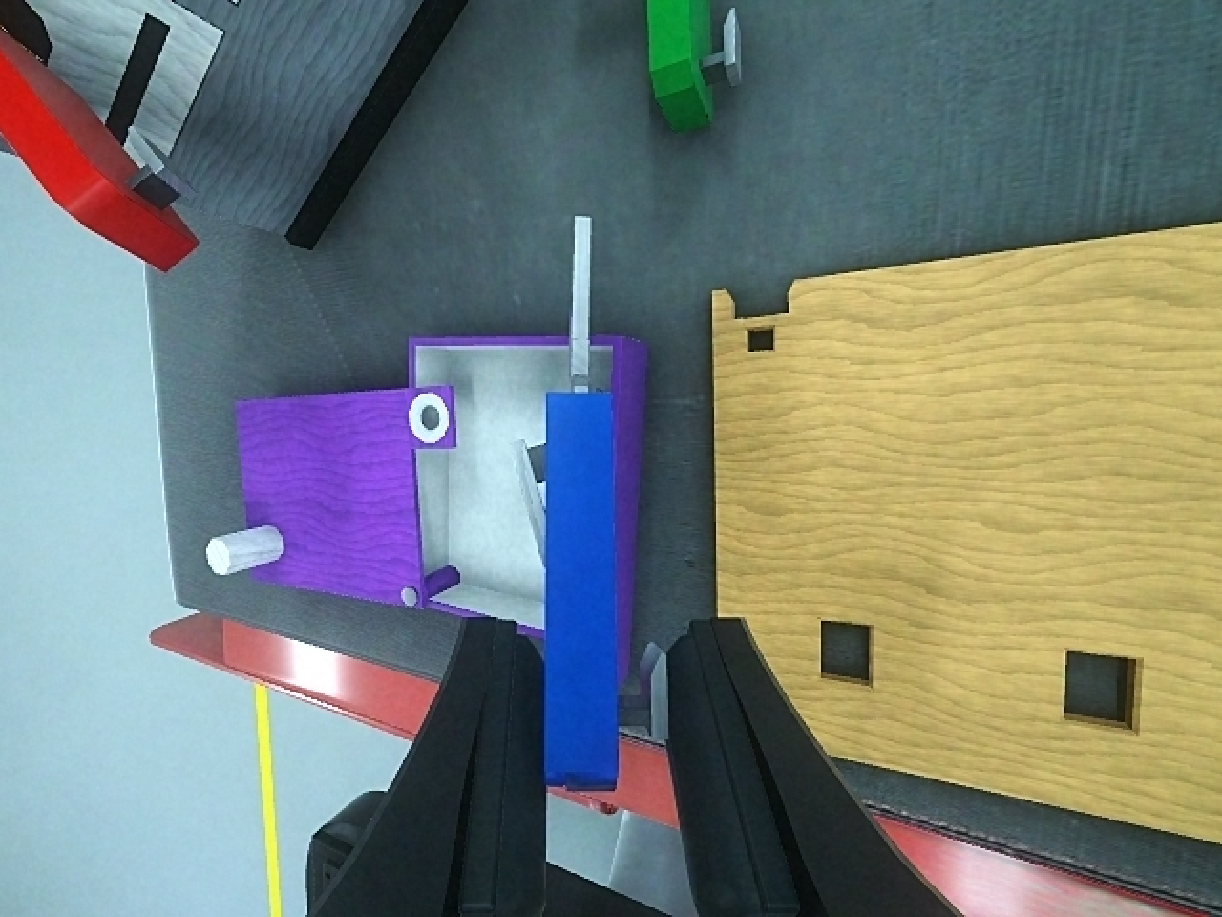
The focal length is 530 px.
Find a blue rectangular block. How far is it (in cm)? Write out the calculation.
Position in the image: (577, 738)
Opposite edges: (571, 391), (612, 790)
Size in the image = sqrt((612 - 571)**2 + (790 - 391)**2) = 401 px
Physical size ~ 6.7 cm
Depth = focal length * physical size / size in the image = 530 * 6.7 / 401 = 8.9 cm
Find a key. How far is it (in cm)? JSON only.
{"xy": [575, 323], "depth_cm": 11.4}
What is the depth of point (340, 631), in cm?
29.1
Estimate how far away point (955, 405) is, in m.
0.152
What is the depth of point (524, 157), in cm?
21.2
